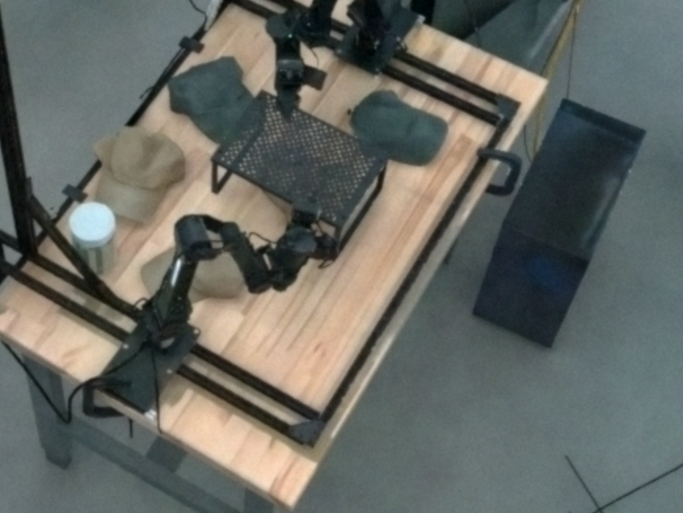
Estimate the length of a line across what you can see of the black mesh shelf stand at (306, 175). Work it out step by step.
True size ≈ 36.0 cm
Endpoints: (226, 135), (369, 207)
Apparent size = √((369 − 226)² + (207 − 135)²) = 160 px
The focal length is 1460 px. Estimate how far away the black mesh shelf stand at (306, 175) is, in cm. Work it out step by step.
Distance from the camera = focal length × true size / apparent size = 1460 × 36.0 / 160 = 328.5 cm
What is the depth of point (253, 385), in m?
3.00
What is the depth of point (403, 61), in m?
3.49
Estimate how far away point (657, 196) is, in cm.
425.8
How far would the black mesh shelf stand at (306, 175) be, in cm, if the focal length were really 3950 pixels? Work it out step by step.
Distance from the camera = focal length × true size / apparent size = 3950 × 36.0 / 160 = 888.8 cm
